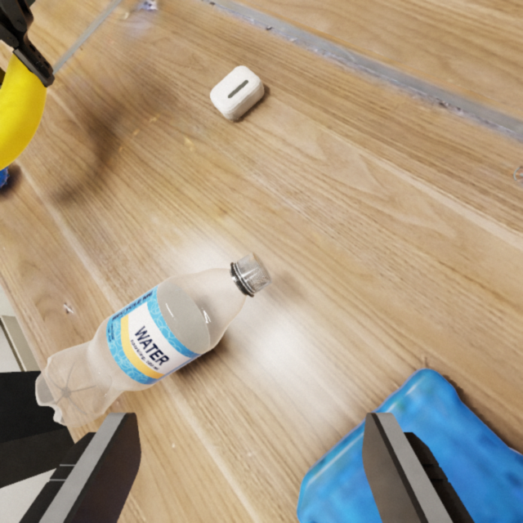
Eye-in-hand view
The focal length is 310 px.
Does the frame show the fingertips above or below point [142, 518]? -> The fingertips appear above point [142, 518] in the frame.
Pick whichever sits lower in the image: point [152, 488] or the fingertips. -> Point [152, 488] is lower in the image.
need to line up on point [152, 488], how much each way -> The in-plane displacement between the gripper axis and point [152, 488] amounts to 9.0 cm to the left and 17.9 cm down.
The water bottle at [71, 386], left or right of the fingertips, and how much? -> To line the gripper up with the water bottle at [71, 386], it needs to move 14.6 cm to the left.
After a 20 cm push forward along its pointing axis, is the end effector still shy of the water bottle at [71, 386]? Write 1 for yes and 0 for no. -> 0
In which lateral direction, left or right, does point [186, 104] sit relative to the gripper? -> Point [186, 104] is positioned to the gripper's left.
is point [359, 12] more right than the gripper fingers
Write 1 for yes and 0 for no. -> 1
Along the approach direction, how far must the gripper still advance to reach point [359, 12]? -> The fingertips would come level with point [359, 12] after a forward move of 31.4 cm.
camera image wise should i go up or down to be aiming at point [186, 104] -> In the camera picture, the vertical way to aim at point [186, 104] is up.
